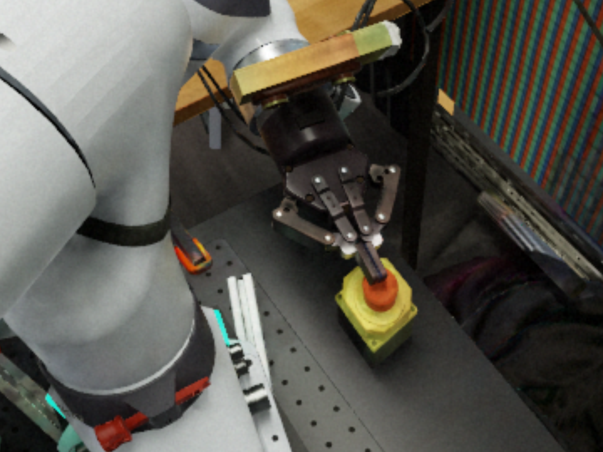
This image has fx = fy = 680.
What's the z-distance of the emergency stop button @ column 379, row 308 from the camera? Tell me briefly. Roughly 0.601 m.
How far from the camera would you say the spot at pixel column 250, row 134 is? Tell me briefly. I'd estimate 2.054 m.
Checking: how far is the spot at pixel column 250, row 134 from the emergency stop button @ column 379, row 308? Tell me briefly. Roughly 1.507 m in a straight line.
What's the z-distance of the spot at pixel column 226, row 153 from the camera? Tell me briefly. That's 2.017 m.
Give me the depth of the spot at pixel column 377, row 136. Tell me briefly. Estimated at 2.013 m.
